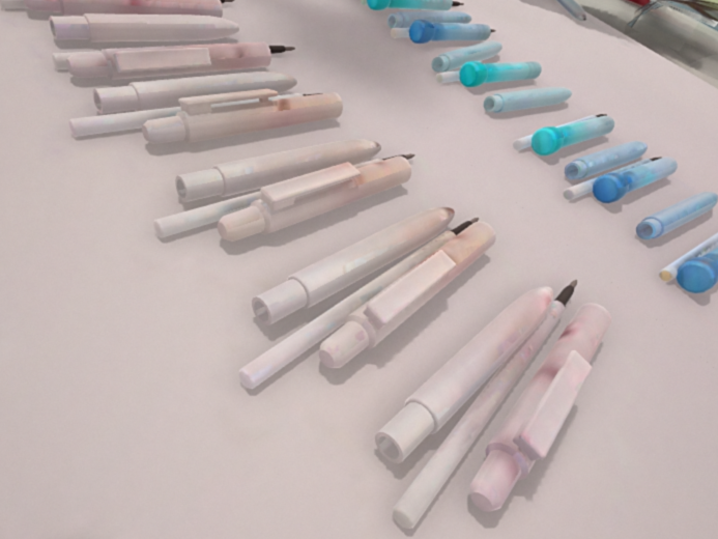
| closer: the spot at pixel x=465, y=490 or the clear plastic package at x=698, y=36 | spot at pixel x=465, y=490 |
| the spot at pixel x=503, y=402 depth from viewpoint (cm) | 13 |
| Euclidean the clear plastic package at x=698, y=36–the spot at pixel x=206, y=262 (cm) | 56 |
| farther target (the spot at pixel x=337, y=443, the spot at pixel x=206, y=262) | spot at pixel x=206, y=262 |
